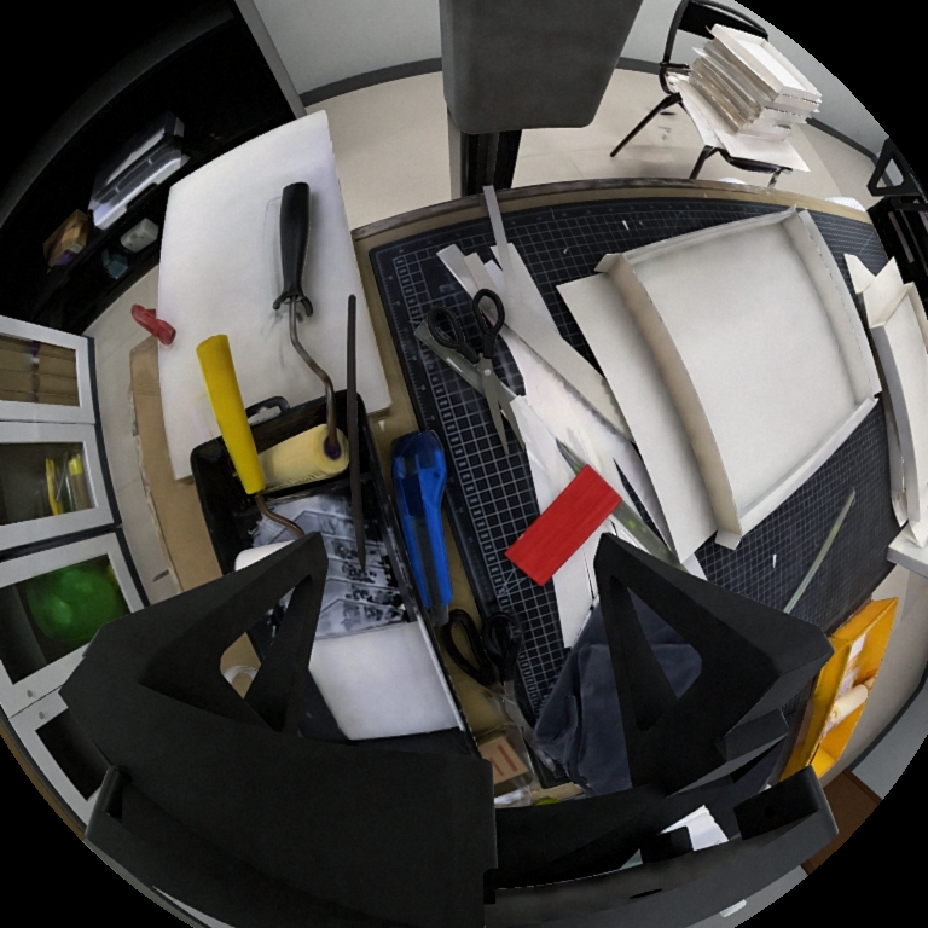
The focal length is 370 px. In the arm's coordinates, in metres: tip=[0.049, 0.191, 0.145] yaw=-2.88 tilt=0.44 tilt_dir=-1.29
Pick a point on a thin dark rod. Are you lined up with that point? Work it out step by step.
Thin dark rod: at (353, 424)
Spot straight below the gripper: (462, 487)
Offset right in the picture ~ -0.070 m
Offset up in the picture ~ 0.046 m
Picture right, in the arm's axes = (cos(yaw), sin(yaw)) = (cos(-2.88), sin(-2.88)) = (-0.966, -0.259)
Picture up, in the arm's axes = (-sin(yaw), cos(yaw)) = (0.259, -0.966)
Move = offset right * picture right + offset up * picture up = -0.070 * (-0.966, -0.259) + 0.046 * (0.259, -0.966) = (0.080, -0.026) m
New position = tip + move = (0.049, 0.191) + (0.080, -0.026) = (0.129, 0.165) m
Distance to move = sqrt(0.080**2 + (-0.026)**2) = 0.084 m
Lined up (within 0.02 m)? 0.084 >= 0.02, so no
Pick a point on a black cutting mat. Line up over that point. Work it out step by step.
Black cutting mat: at (476, 491)
Spot straight below the gripper: (462, 487)
Offset right in the picture ~ 0.012 m
Offset up in the picture ~ -0.003 m
Picture right, in the arm's axes = (cos(yaw), sin(yaw)) = (cos(-2.88), sin(-2.88)) = (-0.966, -0.259)
Picture up, in the arm's axes = (-sin(yaw), cos(yaw)) = (0.259, -0.966)
Move = offset right * picture right + offset up * picture up = 0.012 * (-0.966, -0.259) + (-0.003) * (0.259, -0.966) = (-0.012, 0.000) m
New position = tip + move = (0.049, 0.191) + (-0.012, 0.000) = (0.037, 0.191) m
Distance to move = sqrt((-0.012)**2 + 0.000**2) = 0.012 m
Lined up before moving (within 0.02 m)? 0.012 < 0.02, so yes
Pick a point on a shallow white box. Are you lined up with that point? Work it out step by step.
Shallow white box: at (747, 313)
Spot straight below the gripper: (462, 487)
Offset right in the picture ~ 0.290 m
Offset up in the picture ~ 0.176 m
Picture right, in the arm's axes = (cos(yaw), sin(yaw)) = (cos(-2.88), sin(-2.88)) = (-0.966, -0.259)
Picture up, in the arm's axes = (-sin(yaw), cos(yaw)) = (0.259, -0.966)
Move = offset right * picture right + offset up * picture up = 0.290 * (-0.966, -0.259) + 0.176 * (0.259, -0.966) = (-0.235, -0.245) m
New position = tip + move = (0.049, 0.191) + (-0.235, -0.245) = (-0.186, -0.054) m
Distance to move = sqrt((-0.235)**2 + (-0.245)**2) = 0.339 m
Lined up (within 0.02 m)? 0.339 >= 0.02, so no
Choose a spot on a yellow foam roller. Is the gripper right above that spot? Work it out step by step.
Yellow foam roller: at (283, 470)
Spot straight below the gripper: (462, 487)
Offset right in the picture ~ -0.123 m
Offset up in the picture ~ 0.015 m
Picture right, in the arm's axes = (cos(yaw), sin(yaw)) = (cos(-2.88), sin(-2.88)) = (-0.966, -0.259)
Picture up, in the arm's axes = (-sin(yaw), cos(yaw)) = (0.259, -0.966)
Move = offset right * picture right + offset up * picture up = -0.123 * (-0.966, -0.259) + 0.015 * (0.259, -0.966) = (0.123, 0.017) m
New position = tip + move = (0.049, 0.191) + (0.123, 0.017) = (0.172, 0.208) m
Distance to move = sqrt(0.123**2 + 0.017**2) = 0.124 m
Lined up (within 0.02 m)? 0.124 >= 0.02, so no
